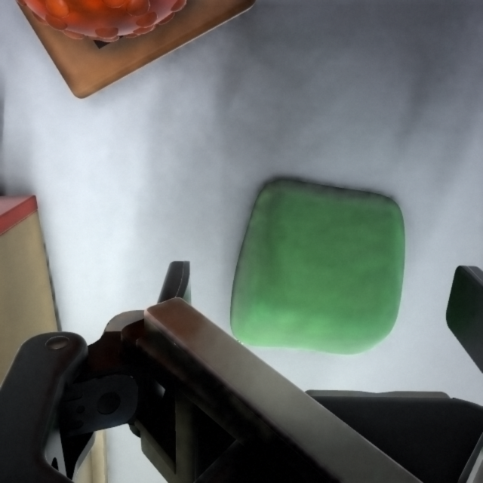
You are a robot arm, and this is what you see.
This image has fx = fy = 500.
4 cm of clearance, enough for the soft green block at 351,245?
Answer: no
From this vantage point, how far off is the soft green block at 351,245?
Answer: roughly 24.8 cm
